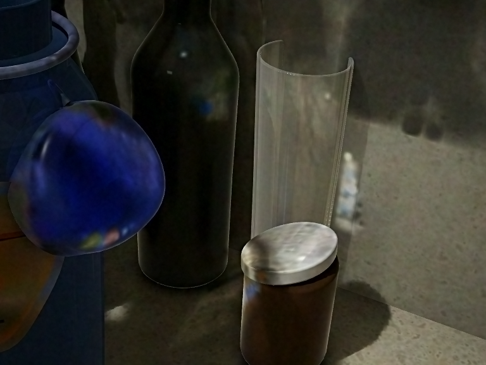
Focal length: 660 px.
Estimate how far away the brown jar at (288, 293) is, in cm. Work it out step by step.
True span ~ 6.2 cm
Edge pixels: (243, 293), (335, 293)
Apparent span = 335 - 243 = 92 px
Distance = focal length * true span / apparent span = 660 * 6.2 / 92 = 44.5 cm
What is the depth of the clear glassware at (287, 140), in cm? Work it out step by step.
True span ~ 6.2 cm
Edge pixels: (254, 139), (342, 142)
Apparent span = sqrt((342 - 254)**2 + (142 - 139)**2) = 88 px
Distance = focal length * true span / apparent span = 660 * 6.2 / 88 = 46.5 cm
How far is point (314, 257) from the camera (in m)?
0.425
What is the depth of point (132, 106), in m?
0.462
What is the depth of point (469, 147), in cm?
45.5
